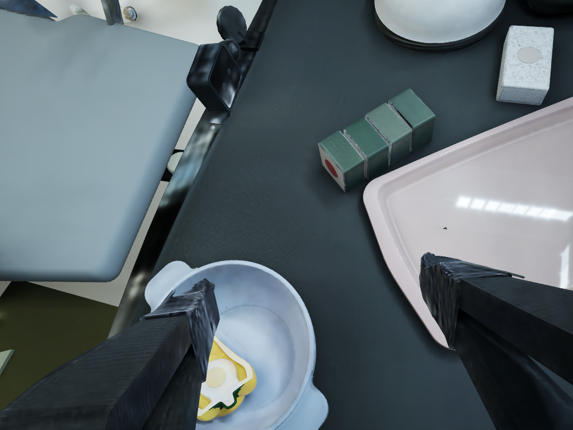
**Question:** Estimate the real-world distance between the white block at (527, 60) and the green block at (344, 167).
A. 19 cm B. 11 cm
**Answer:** A

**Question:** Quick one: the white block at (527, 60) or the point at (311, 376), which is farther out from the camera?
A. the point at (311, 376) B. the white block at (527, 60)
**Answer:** B

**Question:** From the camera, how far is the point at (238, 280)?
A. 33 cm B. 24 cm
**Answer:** A

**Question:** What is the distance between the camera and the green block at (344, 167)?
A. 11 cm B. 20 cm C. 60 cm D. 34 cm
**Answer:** D

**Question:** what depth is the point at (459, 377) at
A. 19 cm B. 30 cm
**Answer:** B

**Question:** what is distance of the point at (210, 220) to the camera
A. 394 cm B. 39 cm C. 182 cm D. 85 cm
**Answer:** B

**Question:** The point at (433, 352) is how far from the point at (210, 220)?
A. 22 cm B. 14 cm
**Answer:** A

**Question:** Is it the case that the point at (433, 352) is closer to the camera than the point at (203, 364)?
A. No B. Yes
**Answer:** A

